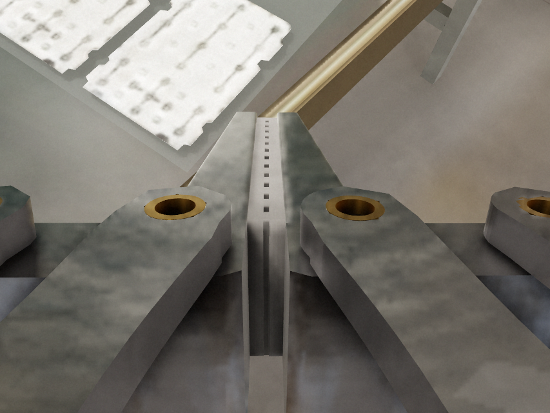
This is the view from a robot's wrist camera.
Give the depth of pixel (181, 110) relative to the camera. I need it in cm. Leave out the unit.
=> 16.0
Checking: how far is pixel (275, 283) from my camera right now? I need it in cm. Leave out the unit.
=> 5.8
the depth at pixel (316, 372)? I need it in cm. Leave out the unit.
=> 4.7
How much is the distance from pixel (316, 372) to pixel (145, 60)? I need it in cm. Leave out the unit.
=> 15.0
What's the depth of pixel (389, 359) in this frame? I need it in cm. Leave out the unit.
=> 2.9
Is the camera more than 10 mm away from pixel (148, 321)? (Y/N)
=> Y.
